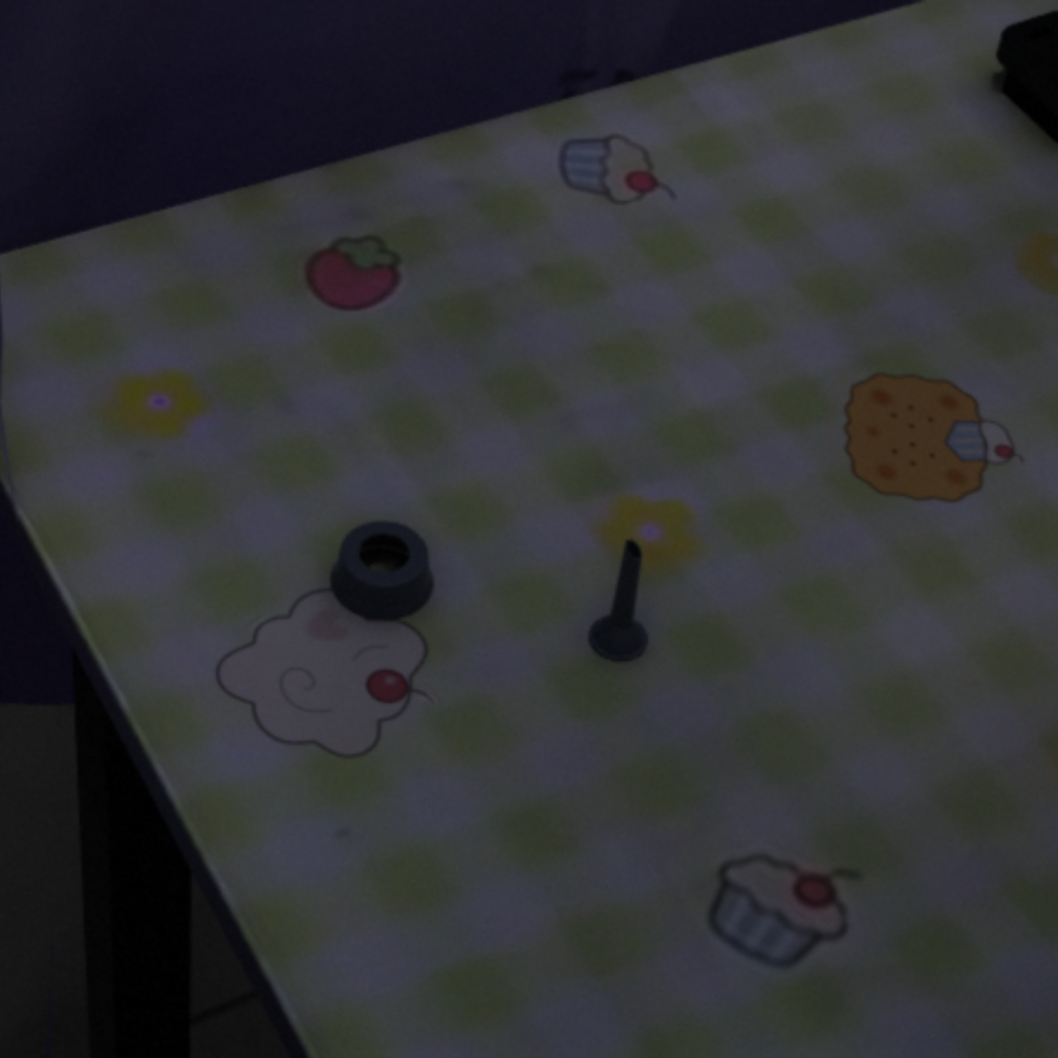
Q1. Grasp planning: width of the grey coupler ring? A rough figure will do. Write numbers in words.
A1. three centimetres

Q2. I want to know how far the grey coupler ring is from the camera. A rough figure will do. Write numbers in words.
A2. ninety-six centimetres

